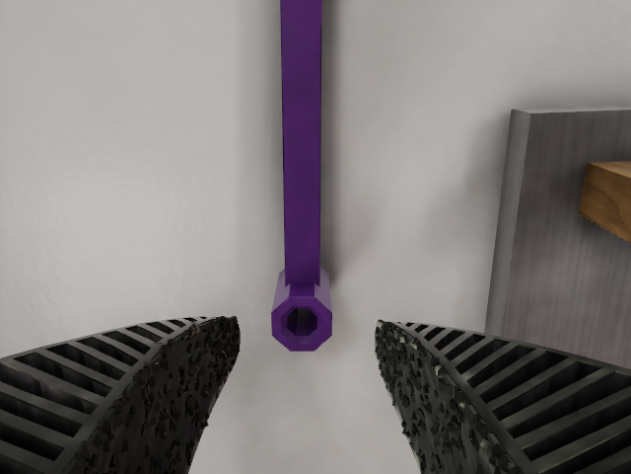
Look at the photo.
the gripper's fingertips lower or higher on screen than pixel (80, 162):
lower
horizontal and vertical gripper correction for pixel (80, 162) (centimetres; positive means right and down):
(-6, -3)
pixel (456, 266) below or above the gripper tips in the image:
above
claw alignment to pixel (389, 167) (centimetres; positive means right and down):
(2, -3)
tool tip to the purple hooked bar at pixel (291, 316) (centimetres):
1
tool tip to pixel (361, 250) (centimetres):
3
